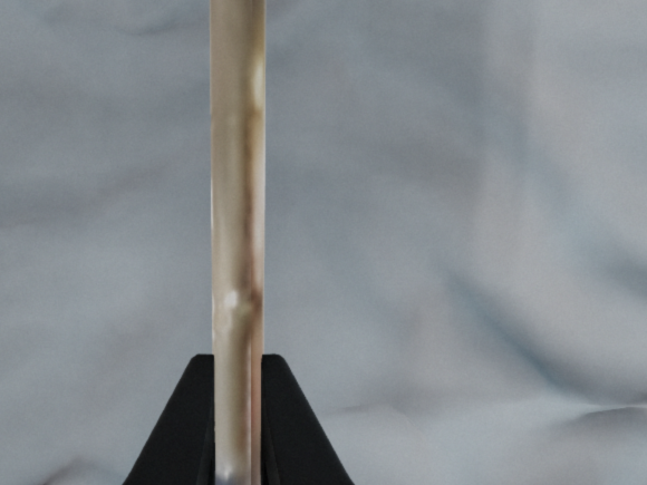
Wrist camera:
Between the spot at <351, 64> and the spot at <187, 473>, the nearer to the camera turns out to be the spot at <187, 473>.
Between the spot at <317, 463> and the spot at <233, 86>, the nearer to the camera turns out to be the spot at <317, 463>.
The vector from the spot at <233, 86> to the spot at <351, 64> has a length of 11.3 centimetres.
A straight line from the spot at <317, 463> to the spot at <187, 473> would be 1.4 centimetres long.
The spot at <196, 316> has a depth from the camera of 18.9 centimetres.
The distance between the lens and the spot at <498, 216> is 20.3 centimetres.
